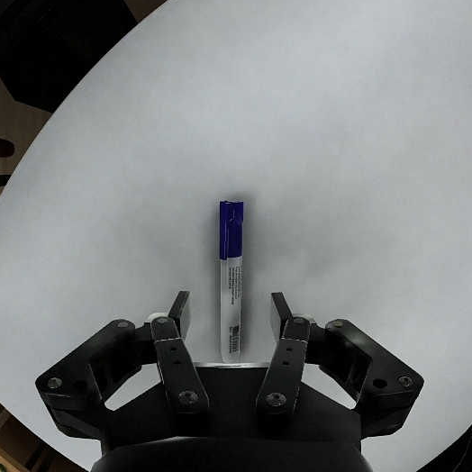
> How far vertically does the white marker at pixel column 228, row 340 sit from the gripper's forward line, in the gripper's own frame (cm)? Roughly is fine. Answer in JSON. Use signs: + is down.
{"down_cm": 4}
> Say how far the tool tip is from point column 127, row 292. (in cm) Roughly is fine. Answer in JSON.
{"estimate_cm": 9}
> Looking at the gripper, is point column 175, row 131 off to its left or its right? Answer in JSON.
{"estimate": "left"}
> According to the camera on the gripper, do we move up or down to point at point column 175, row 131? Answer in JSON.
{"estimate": "up"}
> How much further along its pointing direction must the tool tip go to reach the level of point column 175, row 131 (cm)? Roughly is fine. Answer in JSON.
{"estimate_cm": 3}
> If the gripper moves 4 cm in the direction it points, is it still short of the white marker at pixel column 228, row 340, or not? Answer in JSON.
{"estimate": false}
